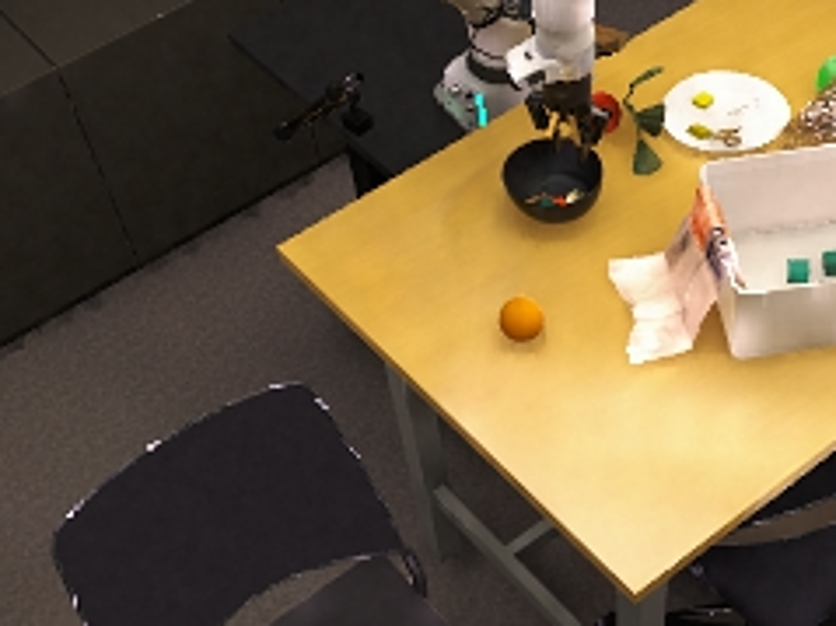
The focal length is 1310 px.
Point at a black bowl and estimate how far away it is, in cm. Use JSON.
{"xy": [557, 169], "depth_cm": 228.9}
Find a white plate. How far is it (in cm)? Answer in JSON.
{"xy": [771, 106], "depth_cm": 234.7}
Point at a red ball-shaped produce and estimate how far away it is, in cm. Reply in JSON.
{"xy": [599, 99], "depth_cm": 229.1}
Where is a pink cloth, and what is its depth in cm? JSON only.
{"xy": [673, 309], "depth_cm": 208.6}
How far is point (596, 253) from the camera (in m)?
2.182
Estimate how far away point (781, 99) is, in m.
2.349
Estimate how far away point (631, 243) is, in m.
2.190
